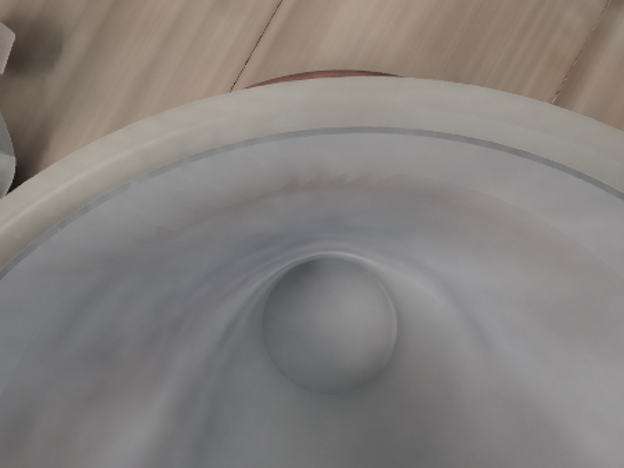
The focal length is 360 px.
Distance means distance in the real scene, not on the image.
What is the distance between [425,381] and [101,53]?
0.218 meters

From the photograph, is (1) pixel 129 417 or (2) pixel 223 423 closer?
(1) pixel 129 417

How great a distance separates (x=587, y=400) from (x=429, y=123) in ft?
0.199

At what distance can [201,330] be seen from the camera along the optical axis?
9.5 cm

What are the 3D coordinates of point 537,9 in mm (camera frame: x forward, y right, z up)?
(183, 118, 117)

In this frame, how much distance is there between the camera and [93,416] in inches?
2.44

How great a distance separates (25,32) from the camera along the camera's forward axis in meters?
0.189

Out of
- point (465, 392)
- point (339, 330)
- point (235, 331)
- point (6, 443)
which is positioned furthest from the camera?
point (339, 330)

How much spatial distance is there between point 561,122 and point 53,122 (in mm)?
229

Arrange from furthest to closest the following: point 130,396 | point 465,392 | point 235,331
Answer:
point 235,331 → point 465,392 → point 130,396

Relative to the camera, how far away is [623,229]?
36 mm

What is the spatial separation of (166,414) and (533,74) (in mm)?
218

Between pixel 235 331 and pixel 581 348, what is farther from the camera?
pixel 235 331

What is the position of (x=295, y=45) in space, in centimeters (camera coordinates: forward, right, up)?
(18.6, -0.9, 9.9)

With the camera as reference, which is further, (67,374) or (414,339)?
(414,339)

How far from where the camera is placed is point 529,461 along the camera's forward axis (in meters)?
0.076

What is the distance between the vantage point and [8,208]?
0.031m

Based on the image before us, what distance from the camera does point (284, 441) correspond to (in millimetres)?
121

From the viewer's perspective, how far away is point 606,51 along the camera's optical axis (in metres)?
0.182

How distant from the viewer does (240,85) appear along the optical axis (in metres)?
0.187

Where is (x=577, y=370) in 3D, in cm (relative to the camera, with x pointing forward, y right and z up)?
(6.1, 4.5, -2.3)

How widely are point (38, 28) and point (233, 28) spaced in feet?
0.339

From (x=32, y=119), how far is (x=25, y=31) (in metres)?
0.047
